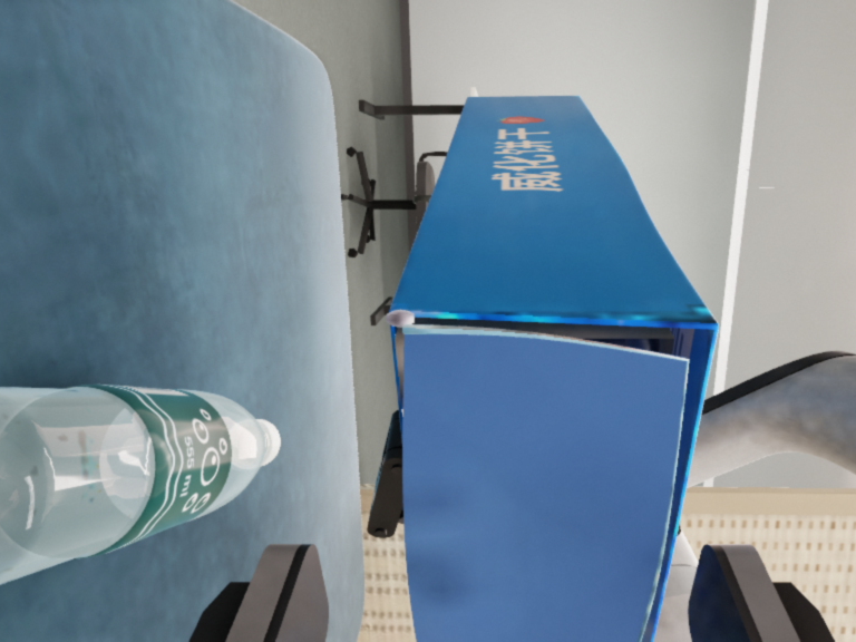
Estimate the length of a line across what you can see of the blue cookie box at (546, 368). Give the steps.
Actual size: about 4.9 cm
Endpoints: (394, 368), (711, 368)
Size in pixels = 711 - 394 = 317 px
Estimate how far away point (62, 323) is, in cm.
26.3
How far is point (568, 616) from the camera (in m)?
0.12
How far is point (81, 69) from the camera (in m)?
0.28
